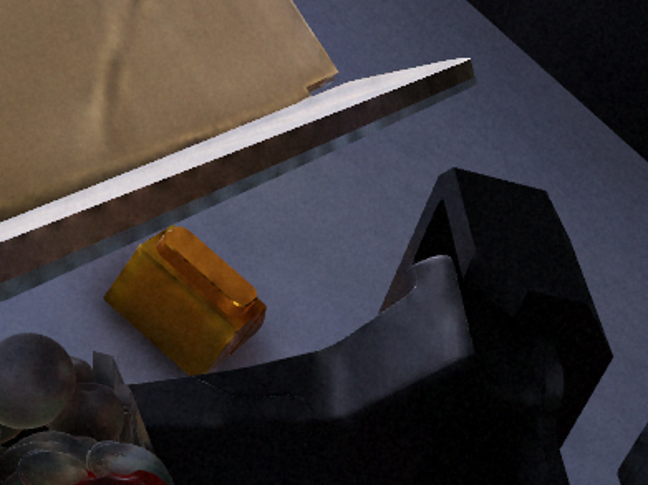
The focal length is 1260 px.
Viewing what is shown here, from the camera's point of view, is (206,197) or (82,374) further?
(82,374)

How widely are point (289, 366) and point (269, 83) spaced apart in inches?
2.82

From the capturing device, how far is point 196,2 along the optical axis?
126 mm

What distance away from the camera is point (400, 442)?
7.42 inches

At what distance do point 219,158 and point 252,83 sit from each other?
0.045 meters

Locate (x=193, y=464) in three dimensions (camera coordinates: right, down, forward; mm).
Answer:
(-19, 32, 183)

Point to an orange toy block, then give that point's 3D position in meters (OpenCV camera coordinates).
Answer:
(171, 267), at (-0.036, 0.006, 0.302)

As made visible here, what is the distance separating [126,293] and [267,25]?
182mm

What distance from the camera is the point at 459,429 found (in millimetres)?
194

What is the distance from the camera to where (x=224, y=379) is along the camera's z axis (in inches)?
7.35

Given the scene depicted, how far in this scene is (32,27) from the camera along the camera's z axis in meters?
0.103

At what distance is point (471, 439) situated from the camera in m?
0.197

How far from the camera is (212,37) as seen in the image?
0.409ft

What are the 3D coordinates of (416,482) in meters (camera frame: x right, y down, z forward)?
(0.015, 0.038, 0.200)

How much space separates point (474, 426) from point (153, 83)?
99 mm

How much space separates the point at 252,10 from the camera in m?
0.134
